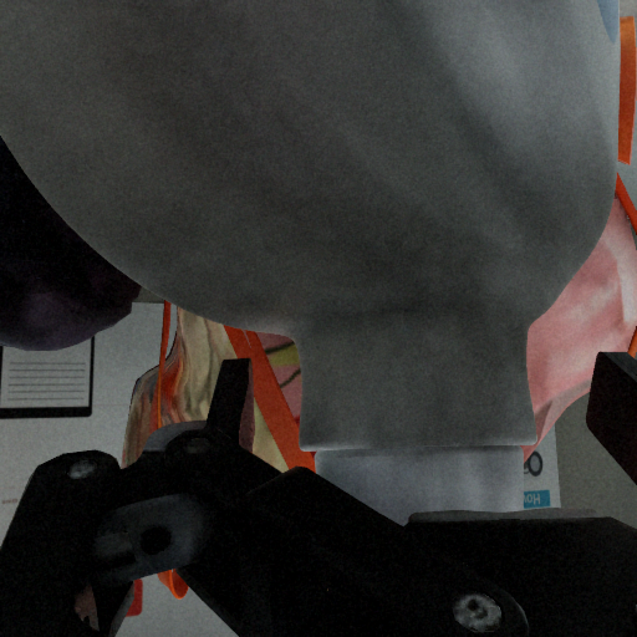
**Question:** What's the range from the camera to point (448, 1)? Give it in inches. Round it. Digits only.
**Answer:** 4

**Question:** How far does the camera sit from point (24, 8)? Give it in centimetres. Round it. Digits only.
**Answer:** 9

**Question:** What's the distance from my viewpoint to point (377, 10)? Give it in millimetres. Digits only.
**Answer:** 108

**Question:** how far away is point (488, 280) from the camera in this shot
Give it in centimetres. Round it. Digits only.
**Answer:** 12

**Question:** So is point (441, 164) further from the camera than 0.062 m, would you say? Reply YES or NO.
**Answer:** YES

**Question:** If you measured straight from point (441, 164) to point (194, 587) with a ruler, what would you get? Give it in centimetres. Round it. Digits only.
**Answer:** 9

